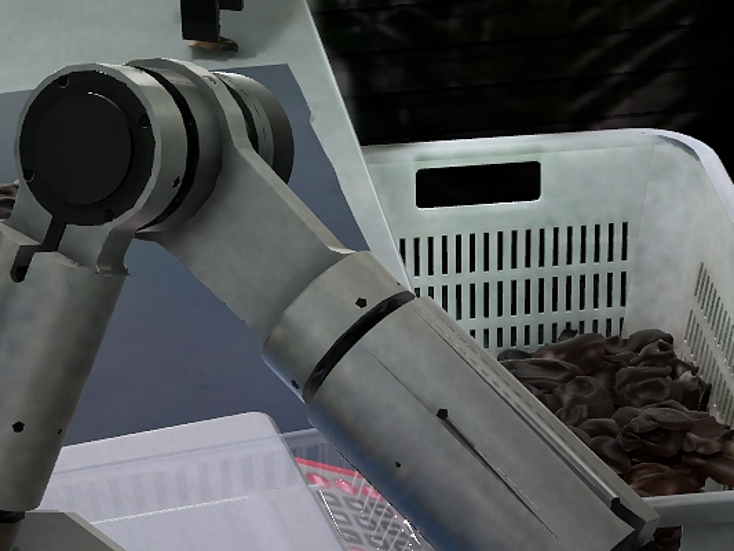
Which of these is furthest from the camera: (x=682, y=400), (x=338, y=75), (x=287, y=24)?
(x=338, y=75)

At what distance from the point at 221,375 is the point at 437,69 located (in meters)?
1.387

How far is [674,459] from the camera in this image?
88.21 inches

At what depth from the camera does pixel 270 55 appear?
2.038 m

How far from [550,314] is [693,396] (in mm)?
202

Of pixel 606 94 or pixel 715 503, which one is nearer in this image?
pixel 715 503

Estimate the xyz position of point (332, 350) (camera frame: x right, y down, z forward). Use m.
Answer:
(-0.011, 0.023, 0.807)

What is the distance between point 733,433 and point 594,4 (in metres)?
0.842

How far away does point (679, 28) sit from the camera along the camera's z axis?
9.822ft

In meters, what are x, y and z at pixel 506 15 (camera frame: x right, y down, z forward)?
(0.158, -0.294, 2.943)

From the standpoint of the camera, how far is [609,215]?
2444 millimetres

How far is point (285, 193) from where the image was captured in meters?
0.795

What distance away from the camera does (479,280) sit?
8.050 feet

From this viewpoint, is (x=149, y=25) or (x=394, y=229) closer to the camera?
(x=149, y=25)

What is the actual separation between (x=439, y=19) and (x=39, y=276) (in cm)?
219.3

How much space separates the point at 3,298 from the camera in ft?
2.531

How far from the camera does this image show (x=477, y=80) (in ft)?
9.764
